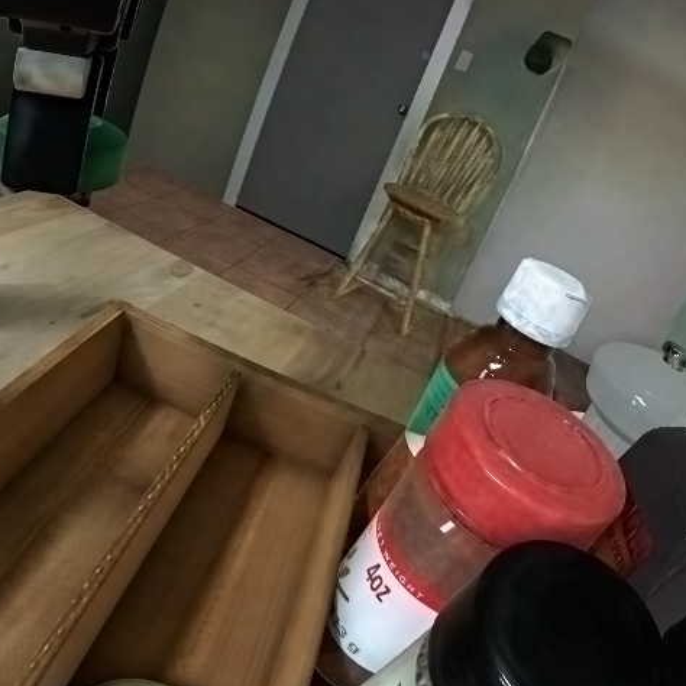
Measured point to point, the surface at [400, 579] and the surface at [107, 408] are 167 mm apart.
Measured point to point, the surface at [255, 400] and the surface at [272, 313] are 156 mm apart.
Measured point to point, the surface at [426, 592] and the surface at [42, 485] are 153 mm apart.
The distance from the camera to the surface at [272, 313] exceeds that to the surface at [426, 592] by 262 mm.
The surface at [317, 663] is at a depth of 164 mm.
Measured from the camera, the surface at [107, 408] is 234 mm away.
